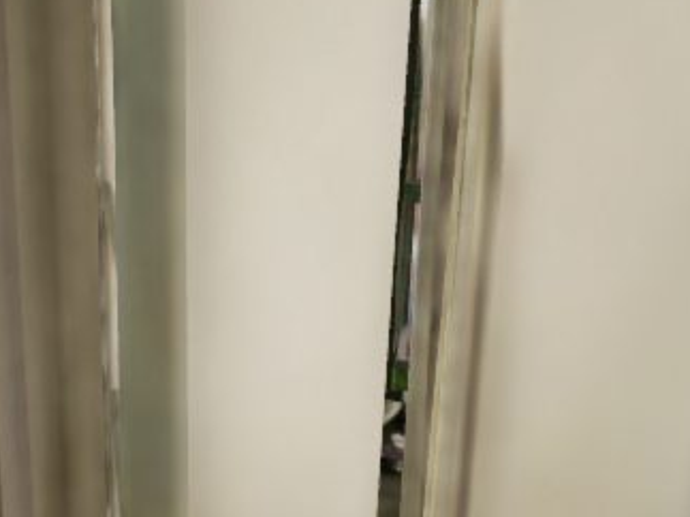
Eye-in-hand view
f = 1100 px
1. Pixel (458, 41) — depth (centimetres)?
29.1 cm
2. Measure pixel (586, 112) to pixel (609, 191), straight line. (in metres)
0.006 m
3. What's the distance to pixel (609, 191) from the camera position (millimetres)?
80 mm
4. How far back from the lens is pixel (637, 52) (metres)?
0.077 m
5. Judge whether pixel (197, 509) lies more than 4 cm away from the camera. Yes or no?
Yes
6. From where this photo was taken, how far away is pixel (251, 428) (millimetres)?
83 mm
